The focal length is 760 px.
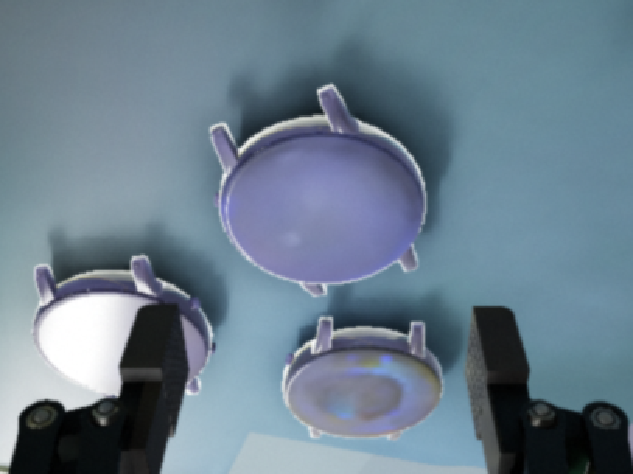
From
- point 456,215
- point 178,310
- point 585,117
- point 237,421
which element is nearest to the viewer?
point 178,310

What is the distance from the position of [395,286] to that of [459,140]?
0.05m

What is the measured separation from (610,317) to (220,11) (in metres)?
0.14

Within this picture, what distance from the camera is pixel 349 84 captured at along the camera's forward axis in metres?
0.17

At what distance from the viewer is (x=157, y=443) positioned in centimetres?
13.2

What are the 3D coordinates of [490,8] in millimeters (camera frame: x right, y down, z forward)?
(35, -46, 151)

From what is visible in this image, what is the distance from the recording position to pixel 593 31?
6.08 inches

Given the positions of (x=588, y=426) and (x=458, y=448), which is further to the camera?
(x=458, y=448)

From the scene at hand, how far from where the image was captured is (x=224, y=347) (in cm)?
23.0

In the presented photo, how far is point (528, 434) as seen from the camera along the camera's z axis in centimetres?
12.0

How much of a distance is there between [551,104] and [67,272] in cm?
13.3

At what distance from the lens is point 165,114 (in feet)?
0.56

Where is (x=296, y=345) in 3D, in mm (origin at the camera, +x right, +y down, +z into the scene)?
(-6, 33, 229)

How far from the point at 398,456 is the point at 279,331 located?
8.2cm

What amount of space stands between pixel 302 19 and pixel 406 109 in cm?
3.2

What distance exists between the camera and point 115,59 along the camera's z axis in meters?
0.16

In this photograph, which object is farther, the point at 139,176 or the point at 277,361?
the point at 277,361

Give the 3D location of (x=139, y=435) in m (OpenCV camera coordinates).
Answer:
(-0.029, 0.033, 0.126)

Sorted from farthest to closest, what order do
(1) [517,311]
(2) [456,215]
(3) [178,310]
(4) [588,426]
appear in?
1. (1) [517,311]
2. (2) [456,215]
3. (3) [178,310]
4. (4) [588,426]

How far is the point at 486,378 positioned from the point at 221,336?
110mm

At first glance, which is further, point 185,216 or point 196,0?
point 185,216

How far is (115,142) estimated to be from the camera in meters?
0.18

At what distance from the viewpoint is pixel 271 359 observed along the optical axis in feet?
0.77
